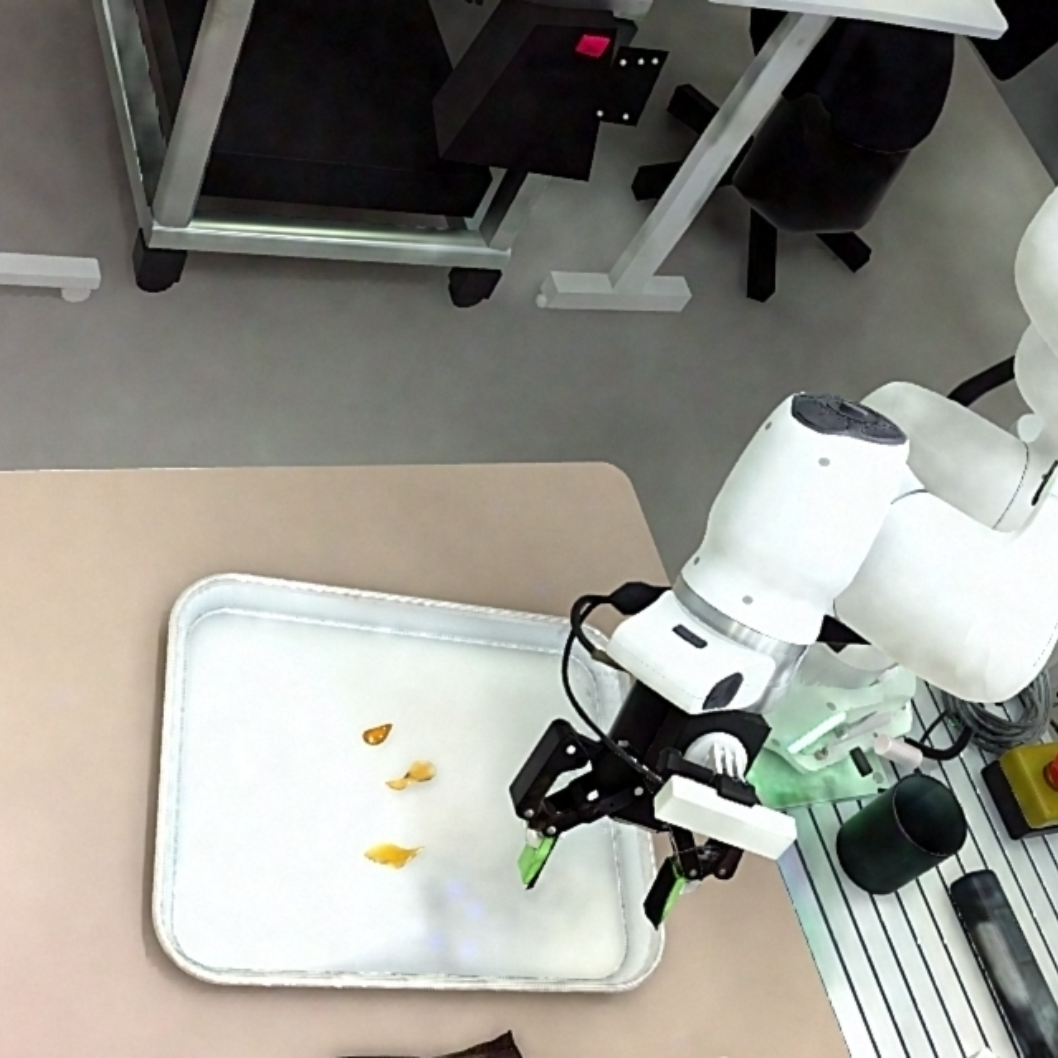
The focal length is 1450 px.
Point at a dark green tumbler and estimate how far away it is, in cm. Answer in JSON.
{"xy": [876, 837], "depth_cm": 130.7}
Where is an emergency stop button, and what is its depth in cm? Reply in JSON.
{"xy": [1050, 792], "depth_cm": 143.2}
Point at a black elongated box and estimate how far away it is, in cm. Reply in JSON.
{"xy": [1024, 996], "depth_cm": 131.3}
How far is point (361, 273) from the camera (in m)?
2.581
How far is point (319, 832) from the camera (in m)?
1.002
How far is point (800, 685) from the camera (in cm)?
131.6
